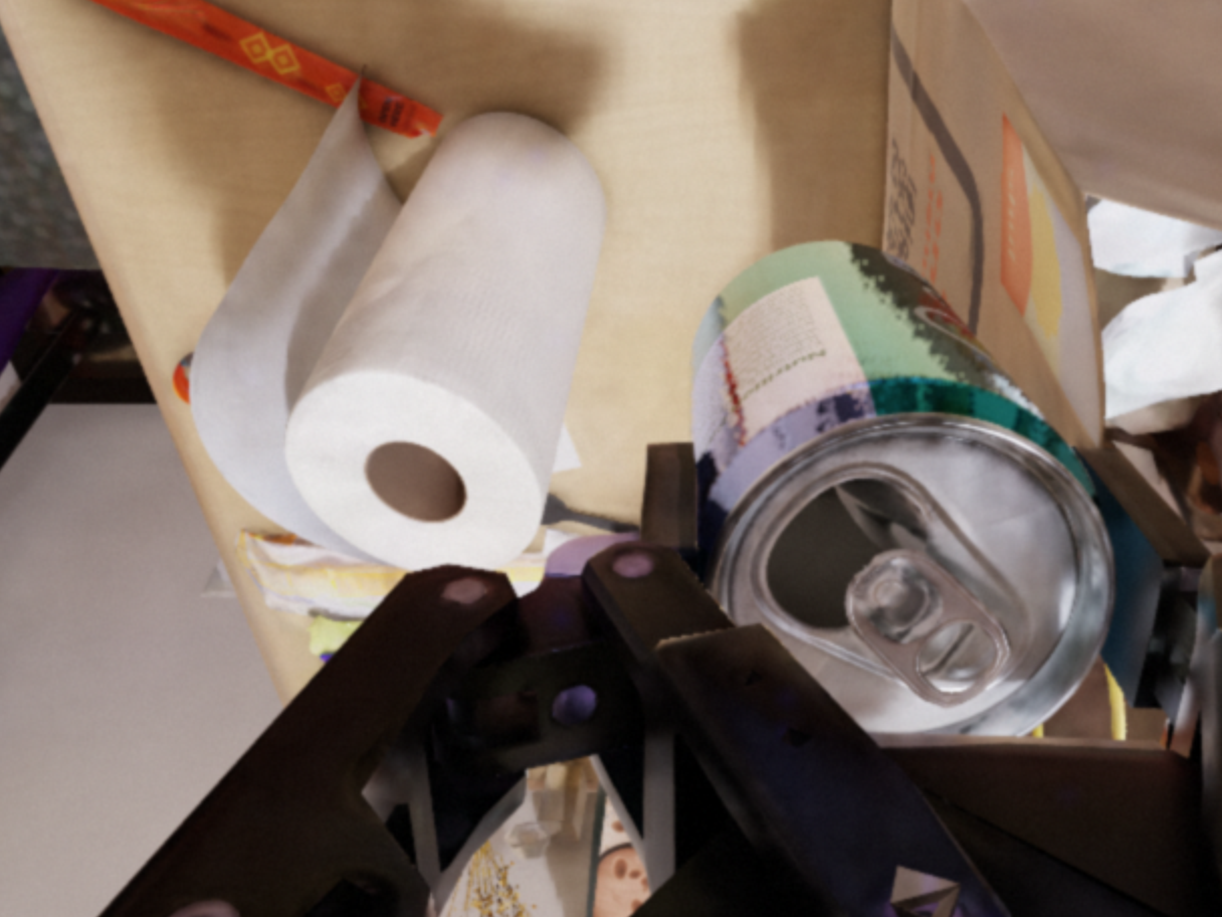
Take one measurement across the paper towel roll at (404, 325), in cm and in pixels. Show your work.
True span ≈ 15.8 cm
Edges: (237, 272), (572, 379)
Span in the image = √((572 − 237)² + (379 − 272)²) = 352 px
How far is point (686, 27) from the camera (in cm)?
60.1
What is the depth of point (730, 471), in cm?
14.1
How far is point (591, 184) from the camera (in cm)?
64.3
